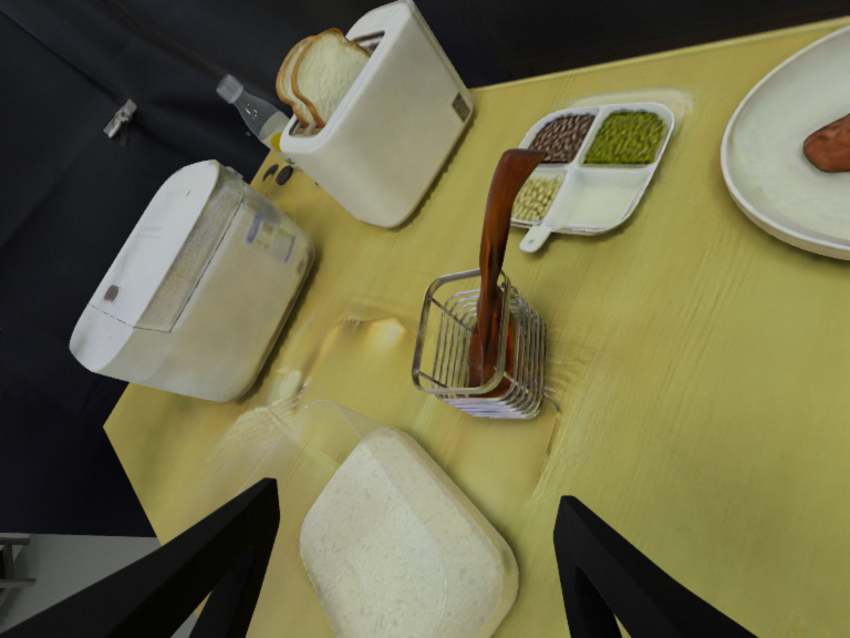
[request] Any idea how wide the white rice cooker is?
[reply] 24.8 cm.
[request] Which is at a greater distance from the camera, the white divided dish or the white rice cooker?
[reply] The white rice cooker.
